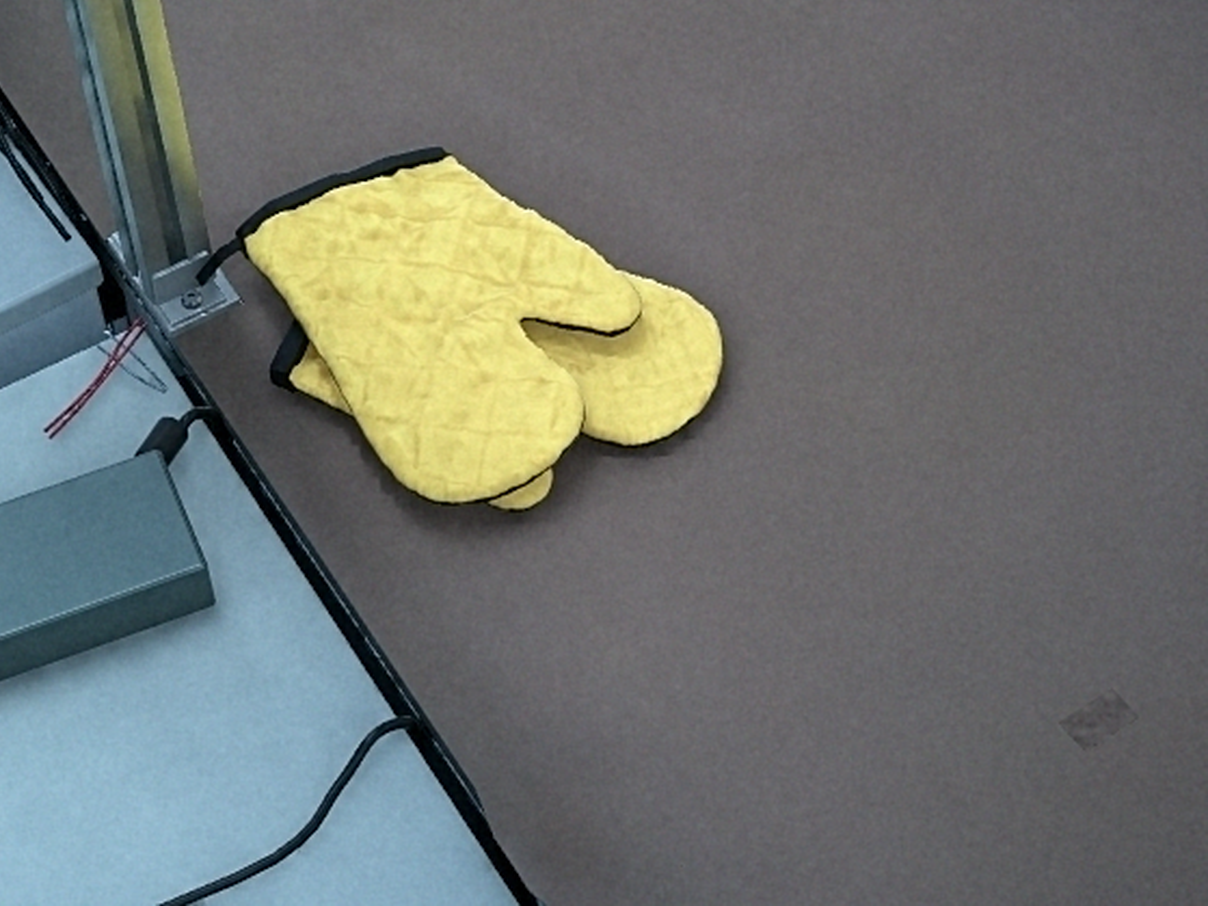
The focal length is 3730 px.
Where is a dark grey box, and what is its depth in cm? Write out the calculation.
Location: (18, 569)
Edge pixels: (34, 491), (90, 650)
Span in the image = √((90 - 34)² + (650 - 491)²) = 169 px
Physical span ≈ 9.1 cm
Distance = focal length × physical span / span in the image = 3730 × 9.1 / 169 = 200.8 cm
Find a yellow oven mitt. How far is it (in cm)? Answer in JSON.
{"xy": [392, 325], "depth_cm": 198.7}
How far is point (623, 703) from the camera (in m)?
1.869
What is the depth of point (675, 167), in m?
2.104
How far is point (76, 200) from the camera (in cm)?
212.4
